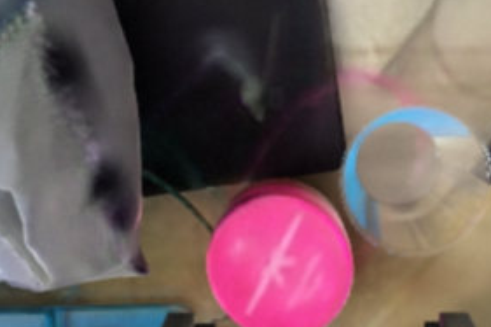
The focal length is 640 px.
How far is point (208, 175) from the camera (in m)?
0.22
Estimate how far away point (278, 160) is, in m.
0.22
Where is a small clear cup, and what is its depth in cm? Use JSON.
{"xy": [421, 180], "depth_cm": 22.5}
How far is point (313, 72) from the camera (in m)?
0.22
